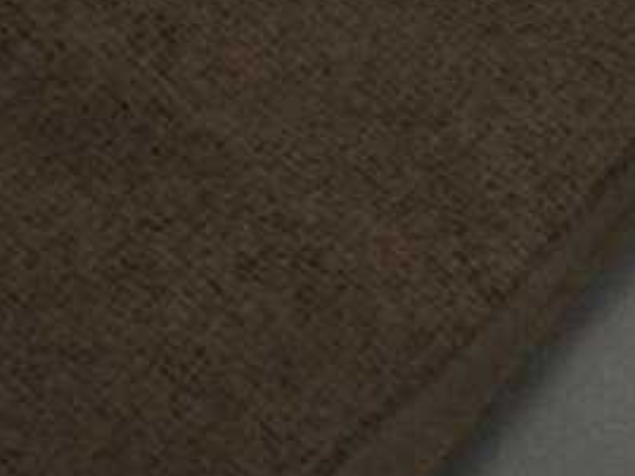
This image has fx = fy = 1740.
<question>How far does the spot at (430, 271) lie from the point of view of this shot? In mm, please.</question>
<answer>274</answer>
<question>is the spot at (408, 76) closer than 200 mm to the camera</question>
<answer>No.</answer>
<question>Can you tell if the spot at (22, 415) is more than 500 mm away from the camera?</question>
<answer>No.</answer>
